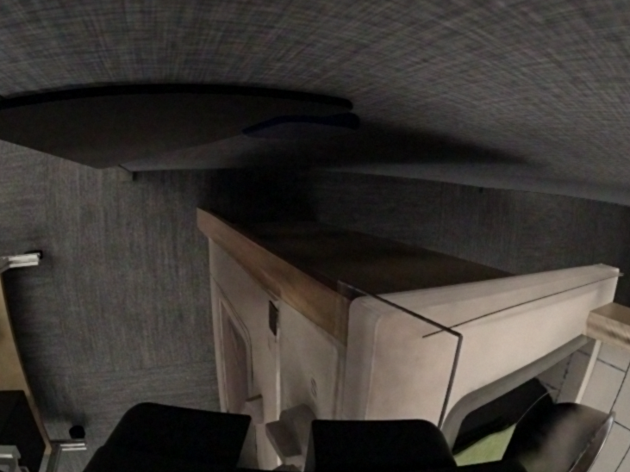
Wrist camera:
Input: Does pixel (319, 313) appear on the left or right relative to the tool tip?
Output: right
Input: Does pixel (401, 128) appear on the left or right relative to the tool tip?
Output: right
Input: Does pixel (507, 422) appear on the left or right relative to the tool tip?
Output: right
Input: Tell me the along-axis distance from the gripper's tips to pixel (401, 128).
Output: 11cm
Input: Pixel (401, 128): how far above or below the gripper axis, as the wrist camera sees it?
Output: 16cm up
